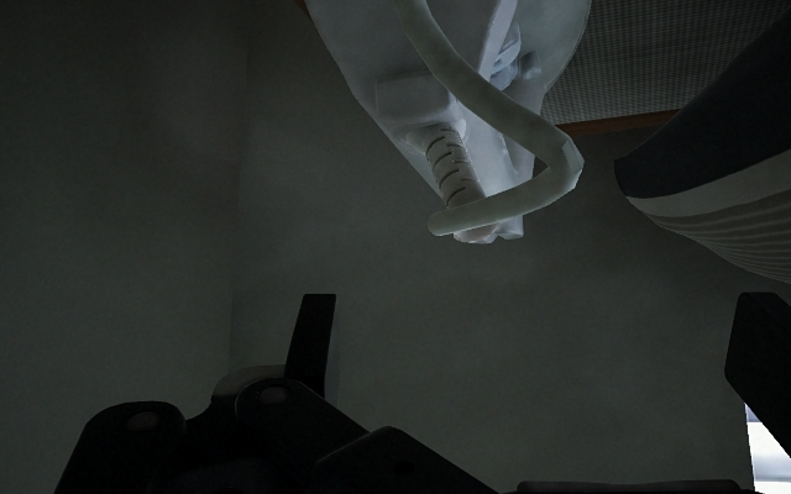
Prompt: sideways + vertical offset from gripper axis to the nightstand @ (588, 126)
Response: Right 113 millimeters; down 36 millimeters

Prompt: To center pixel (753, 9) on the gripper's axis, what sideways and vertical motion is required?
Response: Right 161 millimeters; up 53 millimeters

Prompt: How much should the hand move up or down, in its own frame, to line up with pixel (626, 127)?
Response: Down 37 millimeters

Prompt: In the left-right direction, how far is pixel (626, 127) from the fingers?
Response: Right 141 millimeters

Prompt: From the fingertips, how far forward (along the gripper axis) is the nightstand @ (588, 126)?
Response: Around 380 millimeters

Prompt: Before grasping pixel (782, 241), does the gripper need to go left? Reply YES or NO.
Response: NO

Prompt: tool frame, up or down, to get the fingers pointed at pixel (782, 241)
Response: Down

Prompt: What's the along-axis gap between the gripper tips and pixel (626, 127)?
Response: Around 381 millimeters

